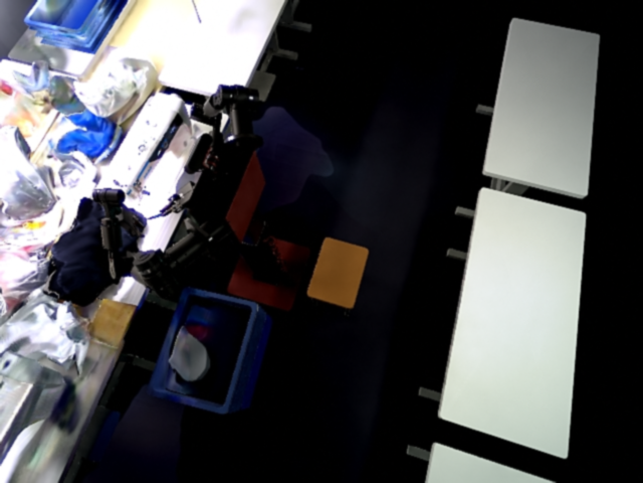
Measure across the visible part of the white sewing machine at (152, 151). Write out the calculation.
Physical span ≈ 28.2 cm
Edge pixels: (135, 143), (181, 167)
Apparent span = sqrt((181 - 135)^2 + (167 - 143)^2) = 52 px
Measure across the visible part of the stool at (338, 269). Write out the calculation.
Physical span ≈ 37.9 cm
Edge pixels: (329, 302), (347, 242)
Apparent span = sqrt((347 - 329)^2 + (302 - 242)^2) = 63 px
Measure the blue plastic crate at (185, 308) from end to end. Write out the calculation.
Physical span ≈ 51.6 cm
Edge pixels: (164, 338), (253, 363)
Apparent span = sqrt((253 - 164)^2 + (363 - 338)^2) = 92 px
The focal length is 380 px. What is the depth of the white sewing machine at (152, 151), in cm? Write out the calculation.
Depth = focal length * physical span / apparent span = 380 * 28.2 / 52 = 206.1 cm
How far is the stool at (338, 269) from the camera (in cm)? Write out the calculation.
Depth = focal length * physical span / apparent span = 380 * 37.9 / 63 = 228.6 cm
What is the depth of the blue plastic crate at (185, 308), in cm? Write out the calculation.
Depth = focal length * physical span / apparent span = 380 * 51.6 / 92 = 213.1 cm
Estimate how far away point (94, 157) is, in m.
2.216
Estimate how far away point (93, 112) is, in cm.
216.3
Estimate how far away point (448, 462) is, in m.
1.634
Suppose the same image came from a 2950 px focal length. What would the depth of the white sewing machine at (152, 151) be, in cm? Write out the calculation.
Depth = focal length * physical span / apparent span = 2950 * 28.2 / 52 = 1599.8 cm
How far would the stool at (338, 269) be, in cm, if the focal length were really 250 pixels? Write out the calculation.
Depth = focal length * physical span / apparent span = 250 * 37.9 / 63 = 150.4 cm
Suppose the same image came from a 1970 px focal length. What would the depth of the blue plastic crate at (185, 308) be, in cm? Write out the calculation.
Depth = focal length * physical span / apparent span = 1970 * 51.6 / 92 = 1104.9 cm
